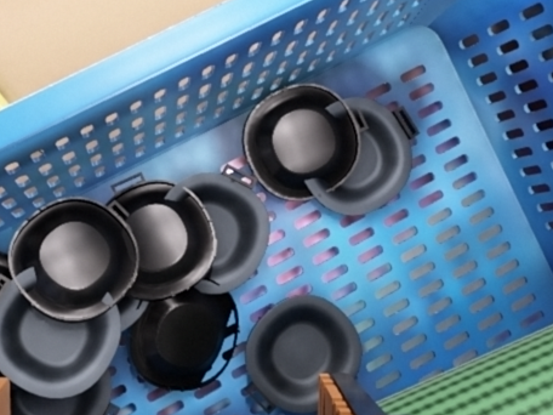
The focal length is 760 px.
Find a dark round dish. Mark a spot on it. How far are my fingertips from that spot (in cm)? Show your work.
Where the fingertips would meet: pixel (164, 408), depth ≈ 16.9 cm
Dark round dish: pixel (73, 236), depth ≈ 37.6 cm
Forward = object depth − fingertip depth = 37.6 − 16.9 = 20.7 cm
Right of the fingertips ≈ -5.2 cm
Down from the fingertips ≈ -3.3 cm
Straight-line distance = √(forward² + right² + down²) = √(20.7² + (-5.2)² + (-3.3)²) = 21.6 cm
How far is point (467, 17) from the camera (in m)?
0.405
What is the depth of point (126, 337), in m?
0.393
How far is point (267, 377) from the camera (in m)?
0.407
